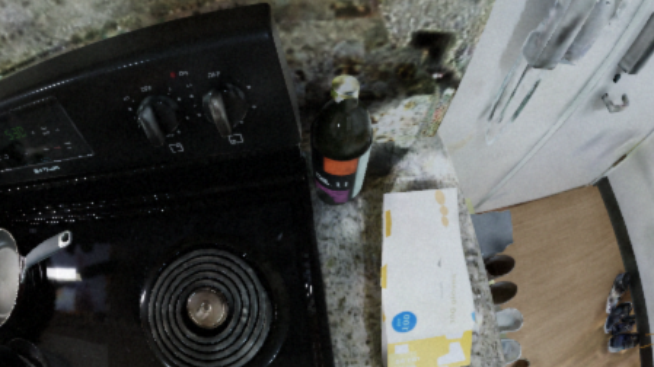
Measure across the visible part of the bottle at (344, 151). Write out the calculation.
True size ≈ 7.6 cm
Endpoints: (312, 151), (369, 151)
Size in the image = 369 - 312 = 57 px
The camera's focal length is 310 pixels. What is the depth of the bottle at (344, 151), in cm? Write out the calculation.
Depth = focal length · true size / size in the image = 310 · 7.6 / 57 = 41.3 cm
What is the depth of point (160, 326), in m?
0.374
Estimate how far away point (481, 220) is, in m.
0.752
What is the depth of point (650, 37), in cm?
37.5
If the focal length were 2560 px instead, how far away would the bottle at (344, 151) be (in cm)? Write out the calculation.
Depth = focal length · true size / size in the image = 2560 · 7.6 / 57 = 341.3 cm
